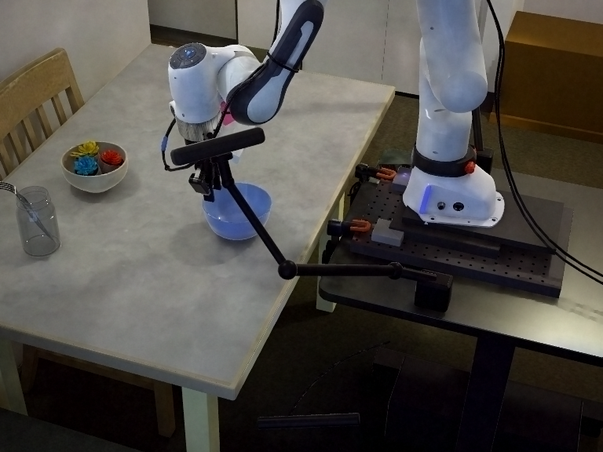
camera range to the clear glass jar seen at (37, 228) (m): 1.85
point (351, 412) depth (m): 2.58
the wooden chair seen at (33, 87) distance to camera (m): 2.29
